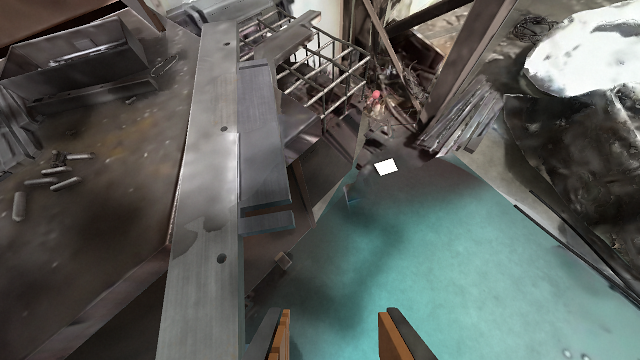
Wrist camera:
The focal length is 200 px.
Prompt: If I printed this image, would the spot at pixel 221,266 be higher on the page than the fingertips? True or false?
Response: True.

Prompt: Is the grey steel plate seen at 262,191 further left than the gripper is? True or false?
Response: true

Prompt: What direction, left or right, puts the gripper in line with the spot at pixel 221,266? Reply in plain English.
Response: With respect to the fingers, the spot at pixel 221,266 is located on the left.

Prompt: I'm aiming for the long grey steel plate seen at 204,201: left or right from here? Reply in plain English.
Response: With respect to the fingers, the long grey steel plate seen at 204,201 is located on the left.

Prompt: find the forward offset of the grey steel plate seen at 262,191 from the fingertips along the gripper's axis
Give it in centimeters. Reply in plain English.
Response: The grey steel plate seen at 262,191 lies ahead of the gripper tips, along the gripper axis, by 15.2 centimeters.

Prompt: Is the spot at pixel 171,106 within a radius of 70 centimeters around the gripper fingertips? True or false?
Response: true

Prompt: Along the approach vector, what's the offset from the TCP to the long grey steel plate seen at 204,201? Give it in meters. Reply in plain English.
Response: Along the gripper's pointing direction, the long grey steel plate seen at 204,201 lies ahead of the fingertips by 0.150 meters.

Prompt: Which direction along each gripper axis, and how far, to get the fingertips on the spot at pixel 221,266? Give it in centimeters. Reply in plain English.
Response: Using the gripper's own axes, the move from the fingertips to the spot at pixel 221,266 is 9.7 centimeters left, 2.3 centimeters down and 12.2 centimeters forward.

